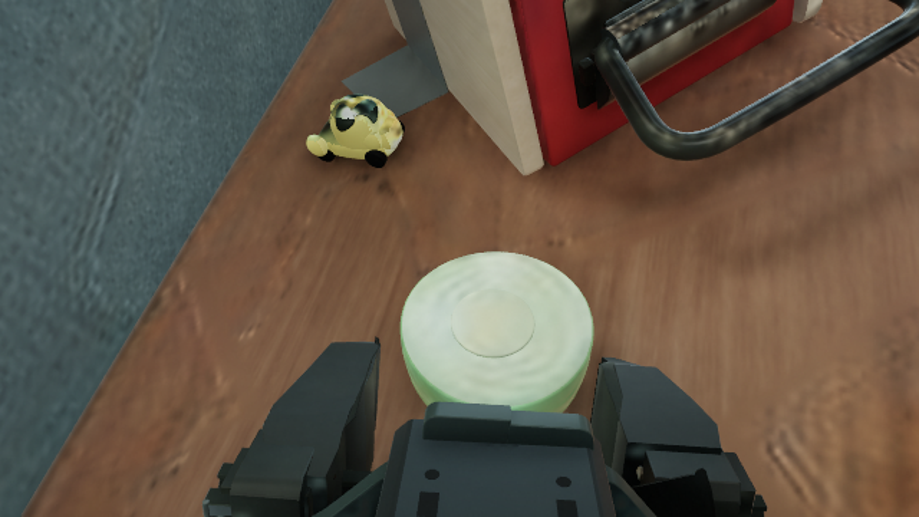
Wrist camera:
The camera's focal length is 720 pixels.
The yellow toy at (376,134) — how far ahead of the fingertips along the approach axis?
131 mm
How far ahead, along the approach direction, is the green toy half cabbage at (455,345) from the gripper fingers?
17 mm
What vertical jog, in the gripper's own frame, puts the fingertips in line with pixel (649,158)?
25 mm up
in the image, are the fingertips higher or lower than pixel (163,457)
higher
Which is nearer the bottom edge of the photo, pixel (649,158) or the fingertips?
the fingertips
